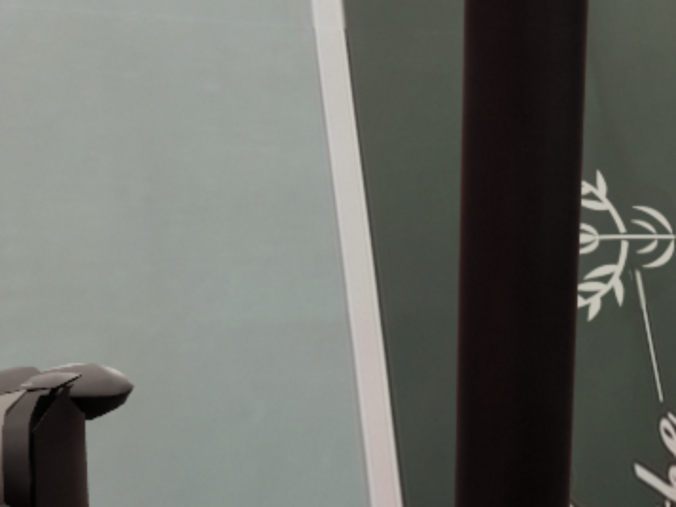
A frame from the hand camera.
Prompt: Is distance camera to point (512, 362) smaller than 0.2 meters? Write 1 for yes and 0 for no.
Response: 1

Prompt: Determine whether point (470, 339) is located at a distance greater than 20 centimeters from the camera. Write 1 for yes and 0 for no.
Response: 0

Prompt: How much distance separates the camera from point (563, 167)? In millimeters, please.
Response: 135 millimeters

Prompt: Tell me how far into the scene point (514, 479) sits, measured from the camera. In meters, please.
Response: 0.141 meters

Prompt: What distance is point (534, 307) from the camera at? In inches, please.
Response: 5.4 inches

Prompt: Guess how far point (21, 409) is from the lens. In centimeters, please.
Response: 8.9 centimeters

